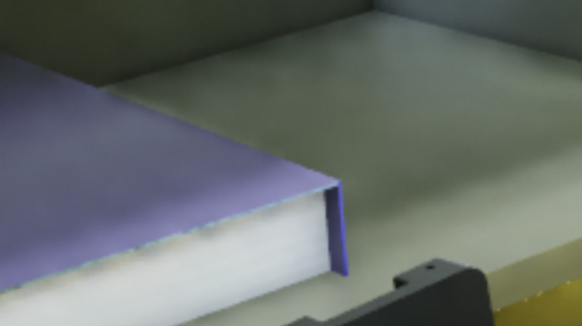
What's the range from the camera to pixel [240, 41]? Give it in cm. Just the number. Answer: 99.7
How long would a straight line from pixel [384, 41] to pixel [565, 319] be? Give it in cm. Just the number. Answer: 15.7
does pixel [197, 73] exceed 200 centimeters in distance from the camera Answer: No
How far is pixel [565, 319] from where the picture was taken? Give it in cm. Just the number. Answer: 99.5
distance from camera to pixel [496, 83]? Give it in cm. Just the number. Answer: 90.9
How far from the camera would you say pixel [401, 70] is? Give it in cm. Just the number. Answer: 93.9
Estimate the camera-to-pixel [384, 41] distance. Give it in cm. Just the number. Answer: 98.7
